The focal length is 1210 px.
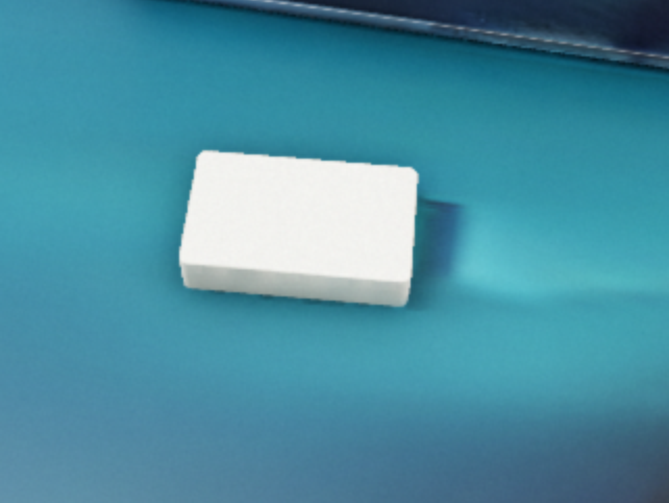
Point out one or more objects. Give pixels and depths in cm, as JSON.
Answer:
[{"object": "small white box", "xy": [296, 230], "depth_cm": 40.0}]

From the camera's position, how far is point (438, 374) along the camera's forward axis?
1.291 feet

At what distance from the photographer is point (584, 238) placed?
0.42 metres

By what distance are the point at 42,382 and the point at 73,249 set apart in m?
0.05

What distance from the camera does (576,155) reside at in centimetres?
43.9

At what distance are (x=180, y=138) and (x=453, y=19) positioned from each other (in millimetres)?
114

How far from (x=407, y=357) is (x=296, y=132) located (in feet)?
0.32

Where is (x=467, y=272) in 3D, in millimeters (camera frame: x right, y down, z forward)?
(46, 7, 413)

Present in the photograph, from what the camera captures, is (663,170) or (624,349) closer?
(624,349)

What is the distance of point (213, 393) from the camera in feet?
1.28

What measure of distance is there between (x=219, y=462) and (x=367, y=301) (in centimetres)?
7.3

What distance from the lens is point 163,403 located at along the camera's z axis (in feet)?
1.27

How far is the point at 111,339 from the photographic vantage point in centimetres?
39.9

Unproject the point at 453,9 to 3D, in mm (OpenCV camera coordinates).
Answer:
(45, -91, 454)

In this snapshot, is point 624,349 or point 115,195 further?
point 115,195

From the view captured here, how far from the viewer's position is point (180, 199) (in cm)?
42.7

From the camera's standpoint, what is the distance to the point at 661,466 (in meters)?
0.38

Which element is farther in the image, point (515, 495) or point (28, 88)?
point (28, 88)
